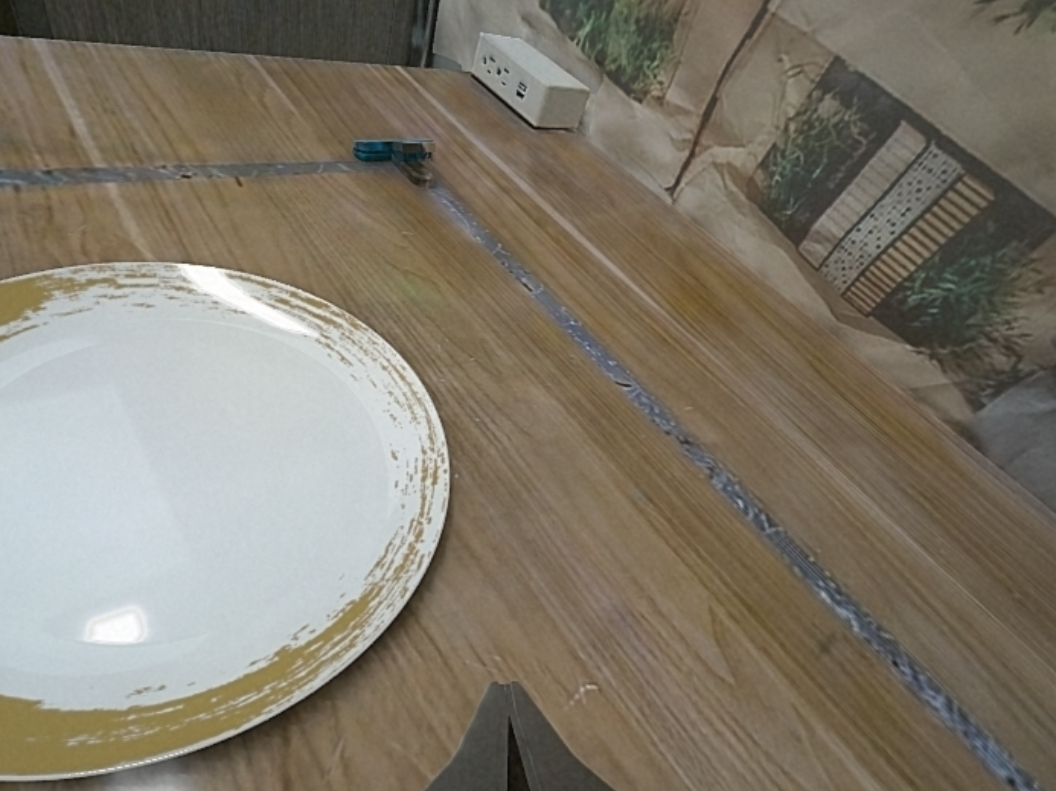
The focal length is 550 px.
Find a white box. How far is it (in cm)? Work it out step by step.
Position in the image: (555, 105)
Edge pixels: (477, 46), (578, 122)
Apparent size = sqrt((578 - 477)^2 + (122 - 46)^2) = 126 px
Real size ≈ 15.5 cm
Distance = focal length * real size / apparent size = 550 * 15.5 / 126 = 67.7 cm
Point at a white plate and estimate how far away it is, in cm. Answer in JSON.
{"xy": [235, 483], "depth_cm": 25.8}
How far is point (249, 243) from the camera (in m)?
0.375
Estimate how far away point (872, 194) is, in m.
0.453
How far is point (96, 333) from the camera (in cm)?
28.9
